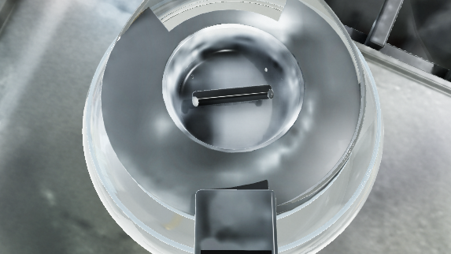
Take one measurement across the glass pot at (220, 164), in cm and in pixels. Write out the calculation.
True size ≈ 11.4 cm
Edge pixels: (113, 218), (376, 86)
Size in the image = √((376 - 113)² + (218 - 86)²) = 294 px
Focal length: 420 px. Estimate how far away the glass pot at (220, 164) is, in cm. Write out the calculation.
Depth = focal length × true size / size in the image = 420 × 11.4 / 294 = 16.3 cm
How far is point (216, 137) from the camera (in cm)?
15.4
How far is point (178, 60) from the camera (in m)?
0.155
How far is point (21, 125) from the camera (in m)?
0.250
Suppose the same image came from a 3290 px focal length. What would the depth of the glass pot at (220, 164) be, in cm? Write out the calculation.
Depth = focal length × true size / size in the image = 3290 × 11.4 / 294 = 127.6 cm
